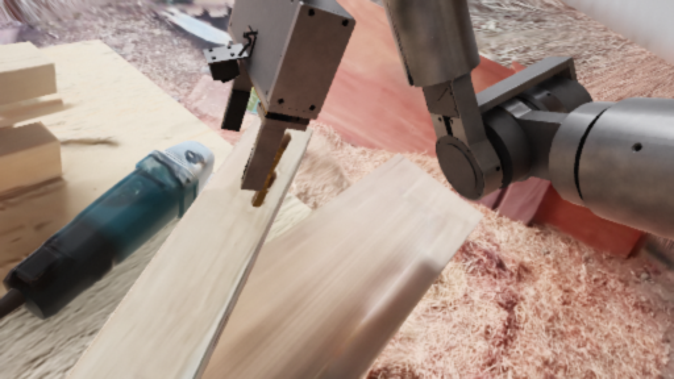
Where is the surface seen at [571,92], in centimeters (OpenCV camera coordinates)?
(23.6, -9.7, 45.4)

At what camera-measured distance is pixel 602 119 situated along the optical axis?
33.3cm

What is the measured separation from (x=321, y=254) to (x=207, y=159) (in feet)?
0.608

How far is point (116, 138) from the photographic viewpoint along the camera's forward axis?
0.638 meters

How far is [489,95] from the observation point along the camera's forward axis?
0.445 m

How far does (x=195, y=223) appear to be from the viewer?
0.420m

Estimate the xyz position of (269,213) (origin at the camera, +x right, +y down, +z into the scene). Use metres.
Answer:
(-0.069, 0.025, 0.461)

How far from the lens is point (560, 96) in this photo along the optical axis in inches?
17.81

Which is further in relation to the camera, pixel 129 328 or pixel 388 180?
pixel 388 180

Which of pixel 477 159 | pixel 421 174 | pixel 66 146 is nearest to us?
pixel 477 159

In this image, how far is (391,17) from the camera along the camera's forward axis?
15.47 inches

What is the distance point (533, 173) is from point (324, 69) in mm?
245

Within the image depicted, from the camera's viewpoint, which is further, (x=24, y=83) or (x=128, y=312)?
(x=24, y=83)

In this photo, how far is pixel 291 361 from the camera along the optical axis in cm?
42.5

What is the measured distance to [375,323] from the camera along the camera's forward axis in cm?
49.1

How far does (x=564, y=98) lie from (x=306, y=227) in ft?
1.045

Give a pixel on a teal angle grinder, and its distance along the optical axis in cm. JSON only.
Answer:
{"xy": [128, 202], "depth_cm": 48.5}

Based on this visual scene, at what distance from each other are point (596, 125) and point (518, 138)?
0.328 feet
